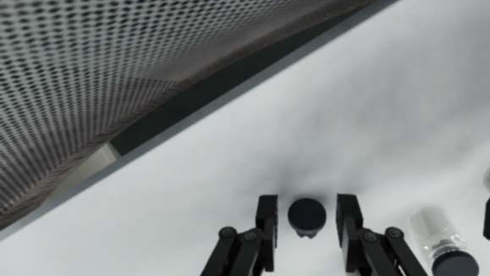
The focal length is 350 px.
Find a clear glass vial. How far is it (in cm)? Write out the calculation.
Pixel: (431, 238)
Endpoints: (416, 248), (457, 227)
Apparent span = √((457 - 416)² + (248 - 227)²) = 46 px
Real span ≈ 2.1 cm
Distance = focal length · real span / apparent span = 350 · 2.1 / 46 = 16.0 cm
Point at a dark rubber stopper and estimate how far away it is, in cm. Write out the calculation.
Pixel: (314, 212)
Endpoints: (293, 203), (320, 230)
Apparent span = √((320 - 293)² + (230 - 203)²) = 38 px
Real span ≈ 1.9 cm
Distance = focal length · real span / apparent span = 350 · 1.9 / 38 = 17.5 cm
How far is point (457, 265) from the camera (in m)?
0.15
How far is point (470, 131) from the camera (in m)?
0.16
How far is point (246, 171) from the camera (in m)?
0.18
